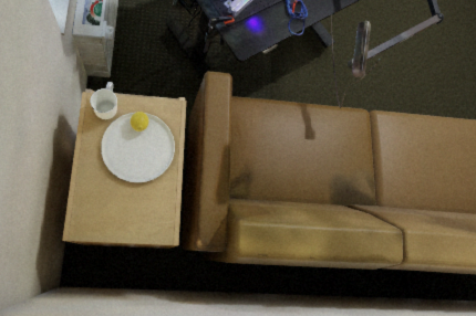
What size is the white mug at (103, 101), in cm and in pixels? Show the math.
Actual size ≈ 11.0 cm
Edges: (100, 89), (108, 119)
Size in the image = √((108 − 100)² + (119 − 89)²) = 31 px
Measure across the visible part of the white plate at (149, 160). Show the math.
Actual size ≈ 26.8 cm
Edges: (100, 147), (174, 147)
Size in the image = 174 − 100 = 74 px
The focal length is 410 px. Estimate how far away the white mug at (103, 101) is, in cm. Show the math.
Distance = focal length × actual size / size in the image = 410 × 11.0 / 31 = 145.5 cm
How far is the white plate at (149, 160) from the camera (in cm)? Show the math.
Distance = focal length × actual size / size in the image = 410 × 26.8 / 74 = 148.5 cm
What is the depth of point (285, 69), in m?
2.547
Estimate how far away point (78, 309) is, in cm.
120.4
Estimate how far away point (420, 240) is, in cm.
142.0
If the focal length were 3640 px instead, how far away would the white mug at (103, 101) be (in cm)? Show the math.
Distance = focal length × actual size / size in the image = 3640 × 11.0 / 31 = 1291.6 cm
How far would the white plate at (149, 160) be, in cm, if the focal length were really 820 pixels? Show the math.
Distance = focal length × actual size / size in the image = 820 × 26.8 / 74 = 297.0 cm
